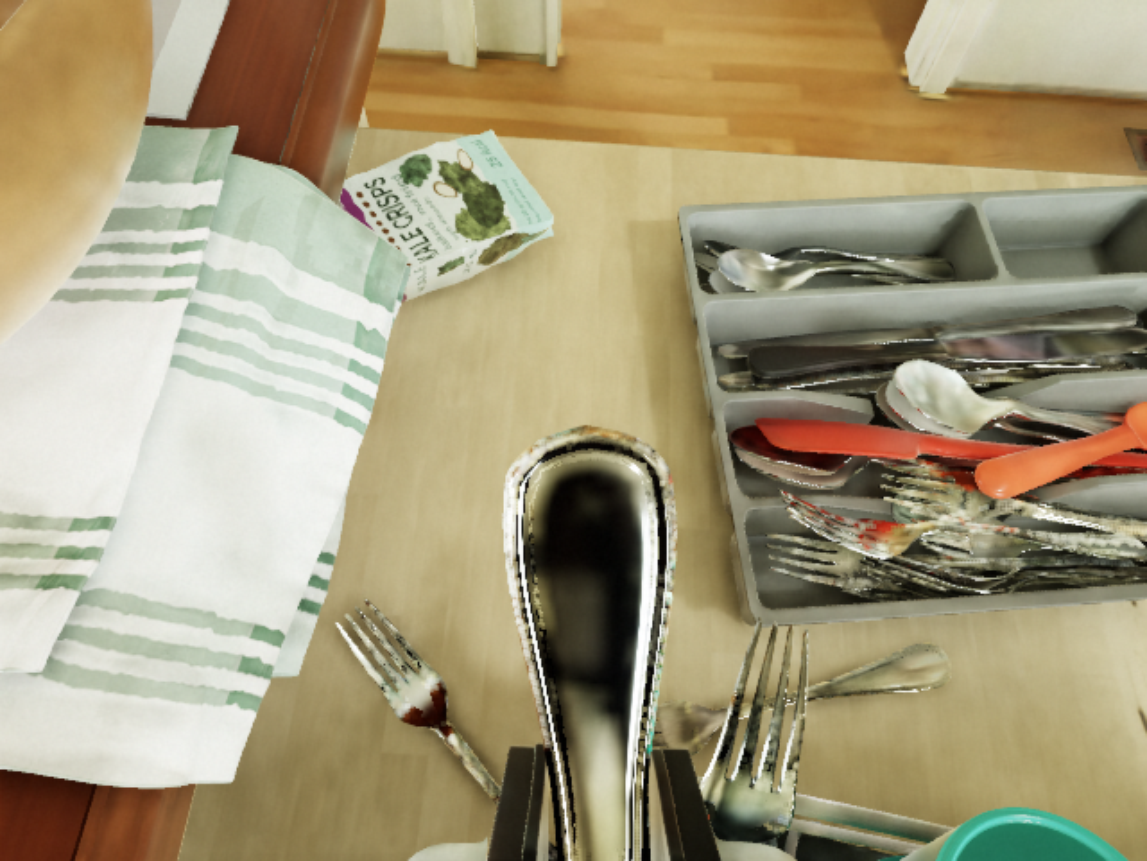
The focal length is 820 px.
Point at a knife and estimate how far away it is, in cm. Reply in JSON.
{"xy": [1052, 323], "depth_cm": 49.6}
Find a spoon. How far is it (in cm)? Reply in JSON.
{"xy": [757, 273], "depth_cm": 50.1}
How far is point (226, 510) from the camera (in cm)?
28.4
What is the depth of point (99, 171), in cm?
23.7
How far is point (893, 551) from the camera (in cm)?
40.6
